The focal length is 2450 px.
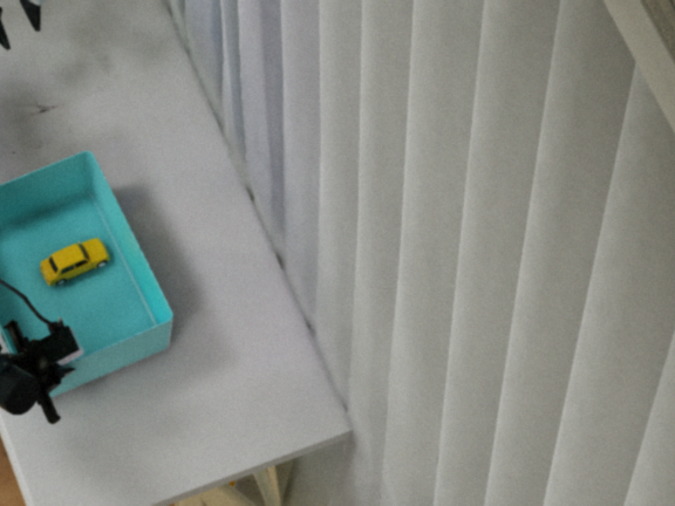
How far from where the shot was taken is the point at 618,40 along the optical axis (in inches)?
74.70

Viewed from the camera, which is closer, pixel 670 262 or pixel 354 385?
pixel 670 262

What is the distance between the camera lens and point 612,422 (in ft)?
7.46

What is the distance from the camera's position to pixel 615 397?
2229mm

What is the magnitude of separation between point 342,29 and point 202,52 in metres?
1.06

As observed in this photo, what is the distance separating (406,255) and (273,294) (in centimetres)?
100.5

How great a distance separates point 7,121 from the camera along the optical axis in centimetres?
398.7

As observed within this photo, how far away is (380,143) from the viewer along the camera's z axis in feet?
9.24

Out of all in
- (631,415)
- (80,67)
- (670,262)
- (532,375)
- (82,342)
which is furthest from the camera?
(80,67)

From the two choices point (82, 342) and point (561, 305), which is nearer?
point (561, 305)

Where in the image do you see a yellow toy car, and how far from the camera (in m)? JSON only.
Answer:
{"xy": [72, 264], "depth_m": 3.816}

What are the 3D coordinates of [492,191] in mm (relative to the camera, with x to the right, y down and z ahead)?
(151, -60, 2383)

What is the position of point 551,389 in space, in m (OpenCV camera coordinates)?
(0.217, 0.139, 2.486)

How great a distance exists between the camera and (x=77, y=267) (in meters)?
3.83

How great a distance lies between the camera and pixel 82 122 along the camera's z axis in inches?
156.92

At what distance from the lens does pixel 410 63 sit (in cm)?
253.7

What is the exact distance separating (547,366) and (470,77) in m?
0.30

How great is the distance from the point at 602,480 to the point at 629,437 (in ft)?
0.42
